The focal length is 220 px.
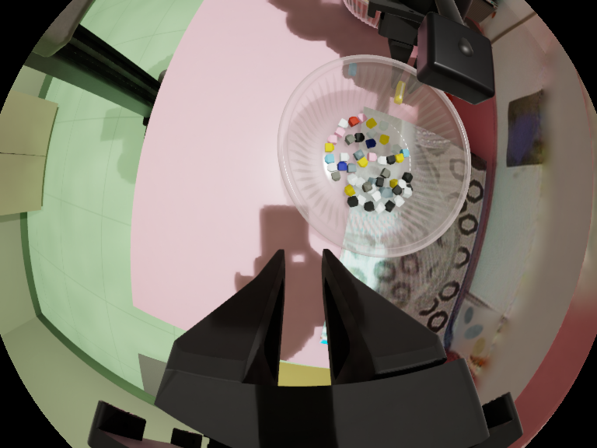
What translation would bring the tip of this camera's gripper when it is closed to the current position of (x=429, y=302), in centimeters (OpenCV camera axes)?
(15.8, 7.9, 10.9)

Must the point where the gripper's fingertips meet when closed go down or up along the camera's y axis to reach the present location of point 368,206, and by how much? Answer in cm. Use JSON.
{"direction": "up", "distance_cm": 3.4}

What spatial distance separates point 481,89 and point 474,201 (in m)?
0.194

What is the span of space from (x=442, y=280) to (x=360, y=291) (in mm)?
223

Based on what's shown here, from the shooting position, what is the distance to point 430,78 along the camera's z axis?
79 mm

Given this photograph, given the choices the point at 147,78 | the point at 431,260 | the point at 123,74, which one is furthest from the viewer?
the point at 147,78

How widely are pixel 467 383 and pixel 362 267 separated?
192mm

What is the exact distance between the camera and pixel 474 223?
0.693 feet

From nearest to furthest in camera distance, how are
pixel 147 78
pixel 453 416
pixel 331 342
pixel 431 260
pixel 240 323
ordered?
pixel 453 416, pixel 240 323, pixel 331 342, pixel 431 260, pixel 147 78

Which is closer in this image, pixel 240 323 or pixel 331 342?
pixel 240 323

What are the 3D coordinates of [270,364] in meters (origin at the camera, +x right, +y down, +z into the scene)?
(-0.012, 0.060, 0.080)

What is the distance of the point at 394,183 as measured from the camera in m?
0.193

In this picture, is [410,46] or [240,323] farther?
[410,46]

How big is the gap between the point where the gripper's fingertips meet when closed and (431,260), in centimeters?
18.3

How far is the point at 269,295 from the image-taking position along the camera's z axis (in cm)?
6.5

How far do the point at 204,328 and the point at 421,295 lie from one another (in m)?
0.251

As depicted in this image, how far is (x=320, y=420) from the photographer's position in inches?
1.14

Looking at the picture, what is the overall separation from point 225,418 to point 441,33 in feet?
0.522

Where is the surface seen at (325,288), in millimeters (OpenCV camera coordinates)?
(13, 31, 101)

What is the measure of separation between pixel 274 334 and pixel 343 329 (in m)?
0.031

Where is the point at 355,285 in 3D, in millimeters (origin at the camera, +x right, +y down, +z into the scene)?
(19, 21, 70)

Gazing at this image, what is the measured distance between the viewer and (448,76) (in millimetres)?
70

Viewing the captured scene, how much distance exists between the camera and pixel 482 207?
0.684 feet

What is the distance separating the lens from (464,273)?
21.9cm

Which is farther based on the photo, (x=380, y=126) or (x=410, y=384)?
(x=380, y=126)

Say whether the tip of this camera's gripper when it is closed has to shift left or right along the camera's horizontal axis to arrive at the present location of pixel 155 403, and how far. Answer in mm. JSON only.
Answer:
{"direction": "left", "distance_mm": 32}

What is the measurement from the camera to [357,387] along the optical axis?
0.033 metres
